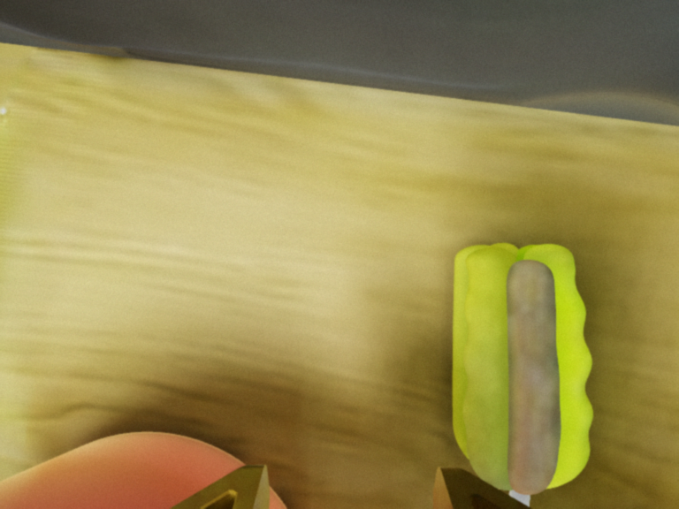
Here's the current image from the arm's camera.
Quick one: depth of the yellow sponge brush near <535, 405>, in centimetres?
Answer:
Maybe 22.7 cm.
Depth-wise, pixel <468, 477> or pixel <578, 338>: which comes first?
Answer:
Looks like pixel <468, 477>.
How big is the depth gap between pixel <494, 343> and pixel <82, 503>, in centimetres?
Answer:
About 5.0 cm.
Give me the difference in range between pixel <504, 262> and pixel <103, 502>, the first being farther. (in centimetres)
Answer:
4.8 cm more distance.
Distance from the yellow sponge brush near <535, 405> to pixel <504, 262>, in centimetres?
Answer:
That's roughly 5.5 cm.
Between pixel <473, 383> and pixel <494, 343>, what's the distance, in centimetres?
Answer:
It comes to 1.9 cm.
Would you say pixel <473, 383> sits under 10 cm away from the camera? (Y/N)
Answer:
N
